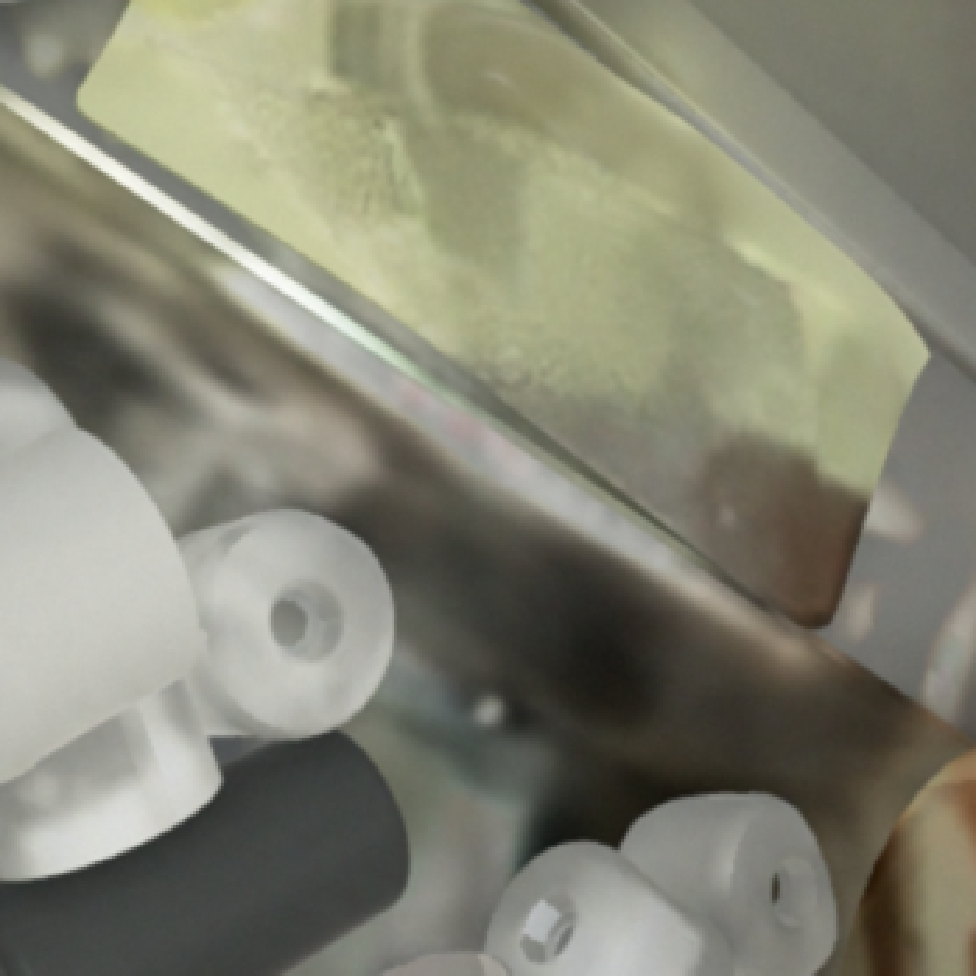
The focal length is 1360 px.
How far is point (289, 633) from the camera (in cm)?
38.8
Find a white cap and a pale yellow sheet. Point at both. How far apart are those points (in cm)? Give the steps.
White cap: pixel (34, 571), depth ~ 24.4 cm
Pale yellow sheet: pixel (627, 336), depth ~ 24.7 cm
Difference across the image ~ 11.5 cm
Depth difference = 24.7 - 24.4 = 0.3 cm
Straight-line distance = sqrt(difference across the image**2 + depth difference**2) = sqrt(11.5**2 + 0.3**2) = 11.5 cm
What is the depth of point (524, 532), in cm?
31.7
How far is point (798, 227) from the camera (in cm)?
28.2
